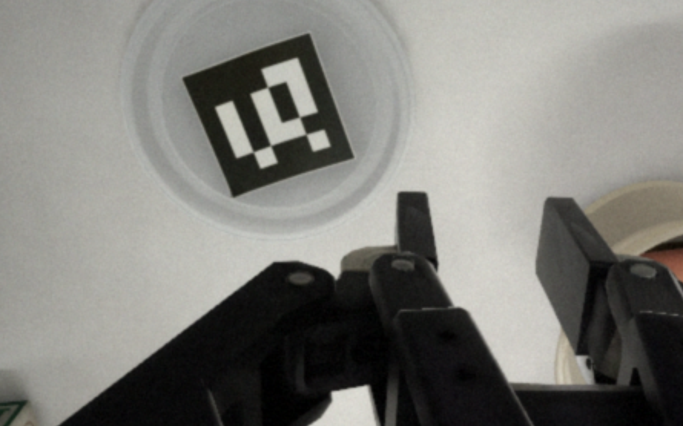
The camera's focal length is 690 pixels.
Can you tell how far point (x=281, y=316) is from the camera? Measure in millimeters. 110 mm
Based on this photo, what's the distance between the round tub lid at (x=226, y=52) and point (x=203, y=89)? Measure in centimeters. 1.8 cm
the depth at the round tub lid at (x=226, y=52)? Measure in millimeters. 278 mm
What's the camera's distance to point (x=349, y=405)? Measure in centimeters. 34.8 cm
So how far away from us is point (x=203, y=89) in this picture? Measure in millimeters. 282 mm
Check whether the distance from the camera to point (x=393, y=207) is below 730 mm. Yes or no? yes
